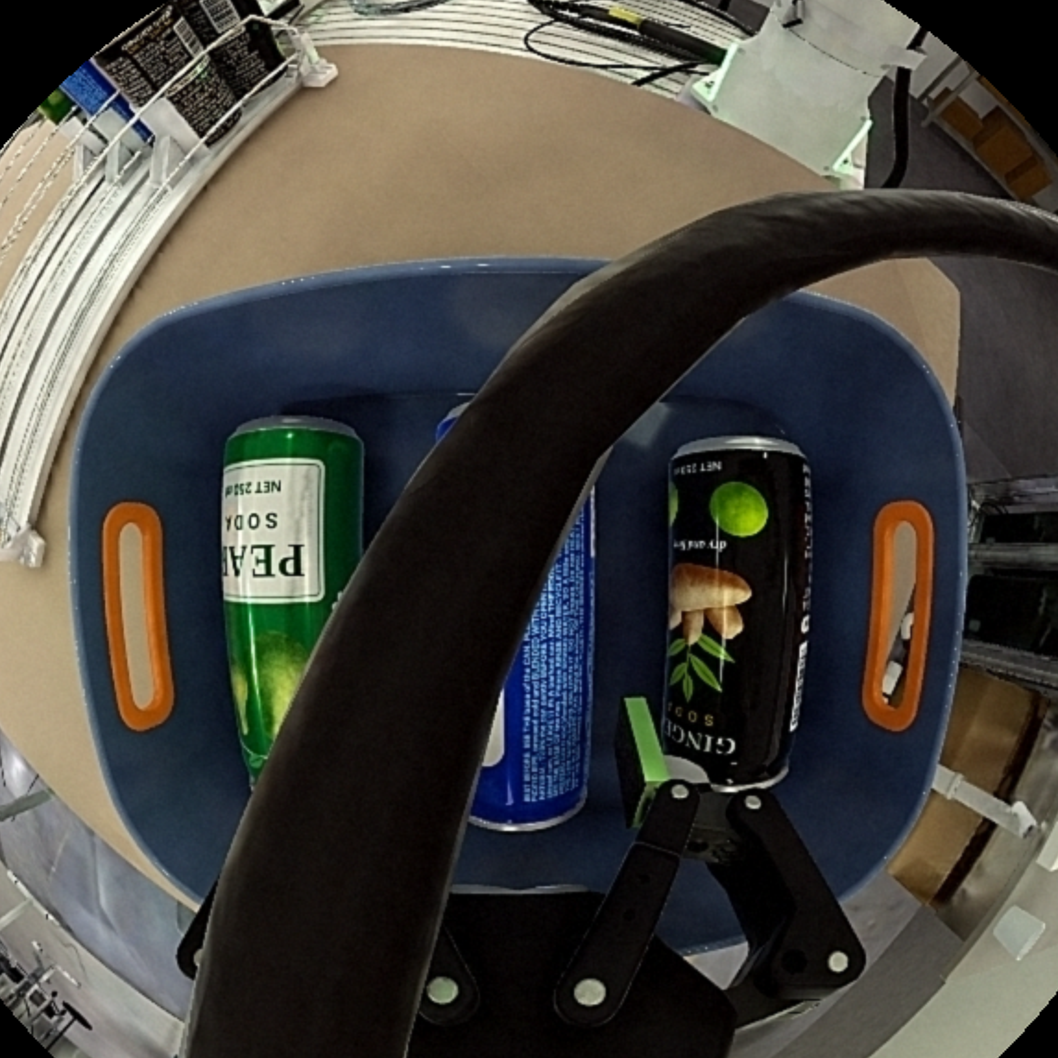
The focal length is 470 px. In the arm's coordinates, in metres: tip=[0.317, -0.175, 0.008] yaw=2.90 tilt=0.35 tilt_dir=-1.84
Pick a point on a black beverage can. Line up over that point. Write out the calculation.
Black beverage can: at (717, 512)
Where the gripper would land: (520, 687)
Error right in the picture ≈ 0.061 m
Error up in the picture ≈ 0.066 m
Picture right, in the arm's axes = (cos(yaw), sin(yaw)) = (cos(2.90), sin(2.90)) = (-0.971, 0.239)
Picture up, in the arm's axes = (-sin(yaw), cos(yaw)) = (-0.239, -0.971)
Move = error right · picture right + error up · picture up = 0.061 · (-0.971, 0.239) + 0.066 · (-0.239, -0.971) = (-0.075, -0.050) m
Target = tip + move = (0.317, -0.175) + (-0.075, -0.050) = (0.242, -0.225) m
Length of the move = √((-0.075)² + (-0.050)²) = 0.090 m
Lined up already (within 0.02 m)? 0.090 ≥ 0.02, so no
